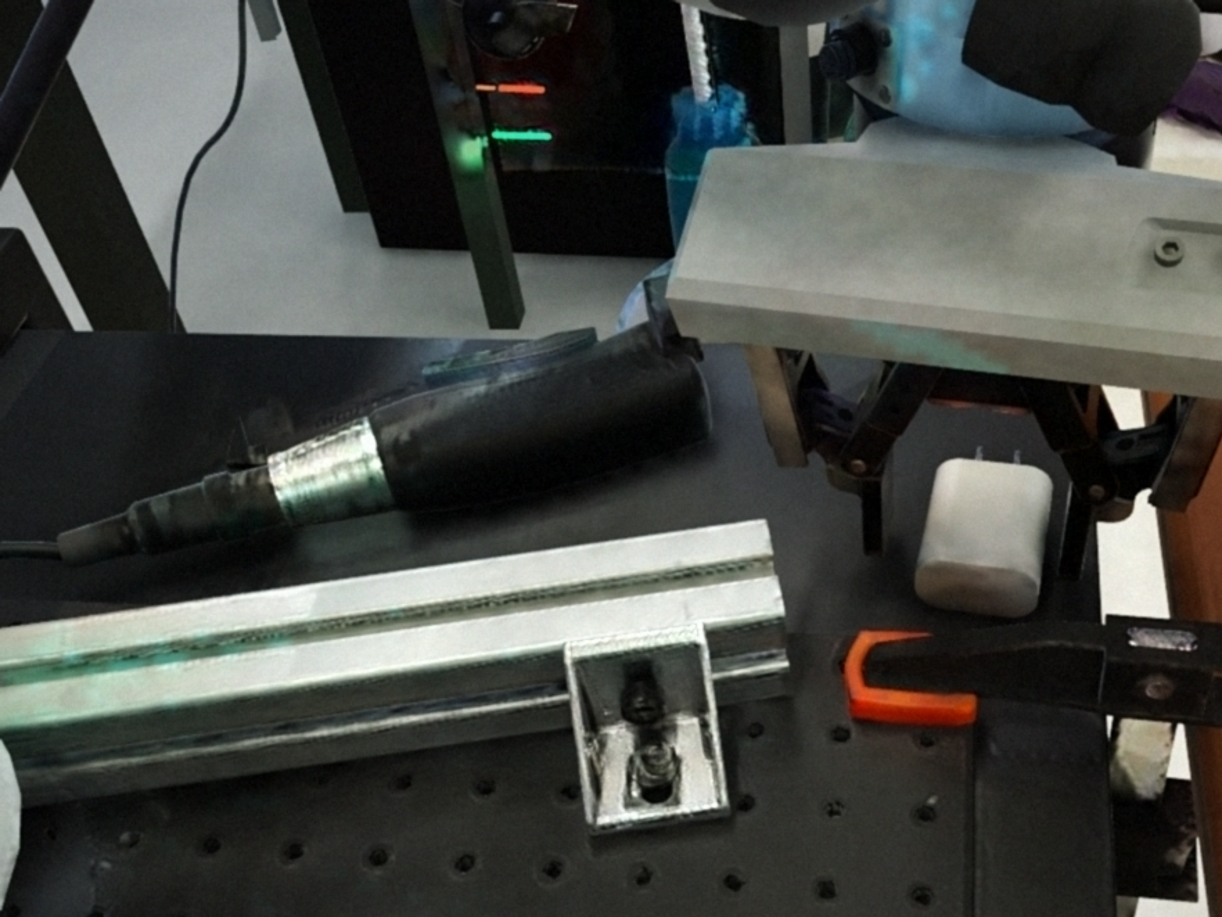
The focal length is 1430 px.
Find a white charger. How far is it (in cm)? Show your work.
Position in the image: (984, 499)
Edge pixels: (973, 611), (992, 462)
Size in pixels = sqrt((992 - 973)^2 + (611 - 462)^2) = 150 px
Physical size: about 5.1 cm
Distance from the camera = focal length * physical size / size in pixels = 1430 * 5.1 / 150 = 48.6 cm
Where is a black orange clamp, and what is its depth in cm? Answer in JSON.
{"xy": [1145, 673], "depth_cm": 39.2}
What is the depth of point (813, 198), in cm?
29.9
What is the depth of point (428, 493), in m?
0.500
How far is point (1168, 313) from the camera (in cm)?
27.5
